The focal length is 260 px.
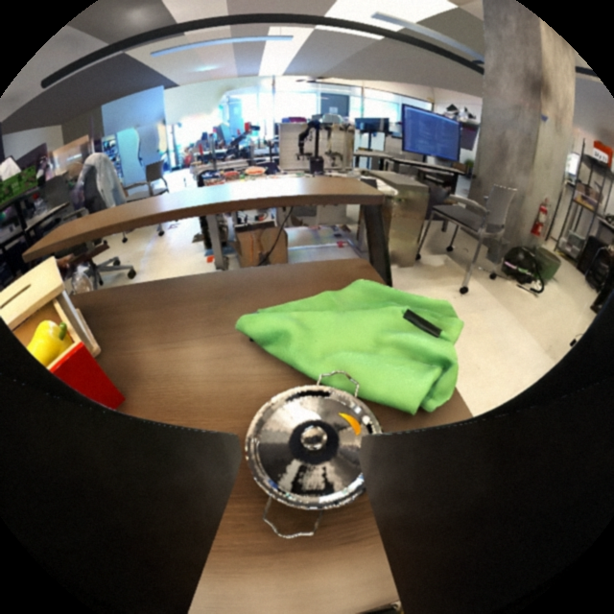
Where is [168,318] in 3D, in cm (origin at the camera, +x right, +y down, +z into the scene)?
(-18.9, 1.6, 31.4)

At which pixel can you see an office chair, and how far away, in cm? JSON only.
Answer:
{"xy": [97, 199], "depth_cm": 119.6}

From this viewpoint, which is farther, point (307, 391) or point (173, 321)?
point (173, 321)

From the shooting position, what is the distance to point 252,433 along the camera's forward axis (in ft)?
0.549

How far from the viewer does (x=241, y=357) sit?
26.6 centimetres

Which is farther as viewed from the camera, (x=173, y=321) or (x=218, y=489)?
(x=173, y=321)

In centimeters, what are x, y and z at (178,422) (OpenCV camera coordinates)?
(-11.9, 10.7, 20.0)

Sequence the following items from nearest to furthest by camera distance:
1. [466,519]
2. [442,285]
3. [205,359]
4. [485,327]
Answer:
[466,519], [205,359], [485,327], [442,285]

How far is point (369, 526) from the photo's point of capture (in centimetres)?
13.4

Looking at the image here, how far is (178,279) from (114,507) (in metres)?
0.423

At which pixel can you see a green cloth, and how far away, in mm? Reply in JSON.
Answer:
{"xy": [353, 342], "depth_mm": 272}

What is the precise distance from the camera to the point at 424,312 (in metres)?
0.304

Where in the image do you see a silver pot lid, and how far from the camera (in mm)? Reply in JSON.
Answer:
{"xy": [331, 476], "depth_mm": 143}

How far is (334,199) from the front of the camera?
0.318 metres

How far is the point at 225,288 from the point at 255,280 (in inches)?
1.86

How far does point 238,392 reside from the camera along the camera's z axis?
9.09 inches

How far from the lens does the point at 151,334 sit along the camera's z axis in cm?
28.9

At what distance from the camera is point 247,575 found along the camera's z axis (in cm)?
10.3

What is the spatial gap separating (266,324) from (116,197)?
1736 mm
